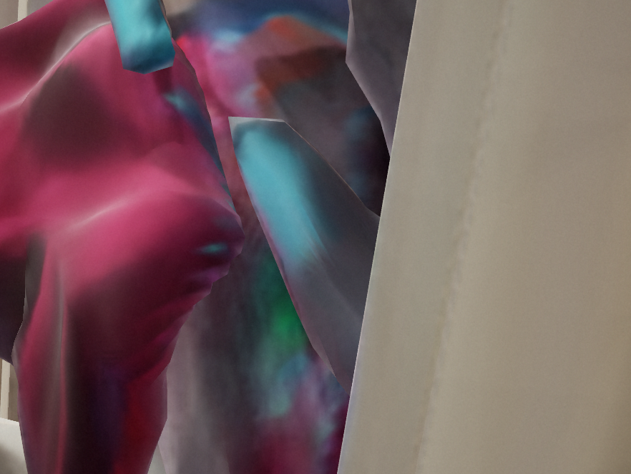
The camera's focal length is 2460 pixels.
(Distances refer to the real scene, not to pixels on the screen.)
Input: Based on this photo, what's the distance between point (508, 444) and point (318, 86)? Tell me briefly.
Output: I get 267mm.
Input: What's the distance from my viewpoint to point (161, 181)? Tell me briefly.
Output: Roughly 411mm.
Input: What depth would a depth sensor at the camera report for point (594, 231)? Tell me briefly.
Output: Somewhere near 249mm.
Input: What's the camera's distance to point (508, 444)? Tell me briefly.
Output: Estimated at 265mm.
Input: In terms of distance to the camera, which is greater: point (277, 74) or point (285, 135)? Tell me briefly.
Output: Point (277, 74) is farther.
